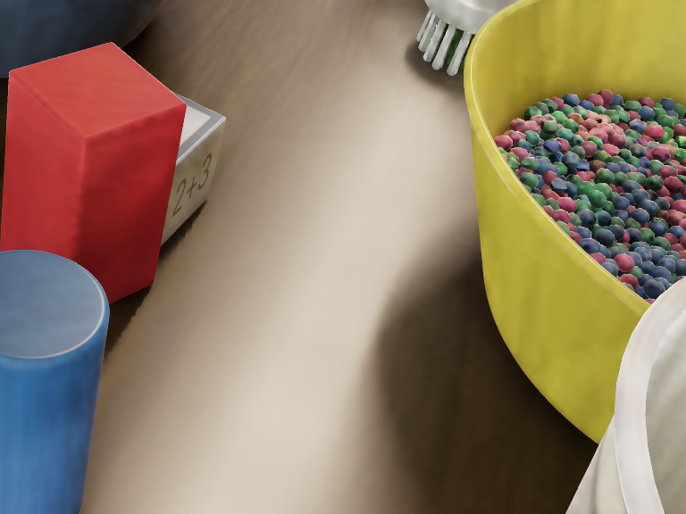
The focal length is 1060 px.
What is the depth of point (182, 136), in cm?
28.3
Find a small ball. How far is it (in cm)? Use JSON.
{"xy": [644, 153], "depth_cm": 31.4}
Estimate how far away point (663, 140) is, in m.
0.323
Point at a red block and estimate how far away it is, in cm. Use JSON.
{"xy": [114, 145], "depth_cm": 23.5}
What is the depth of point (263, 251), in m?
0.301
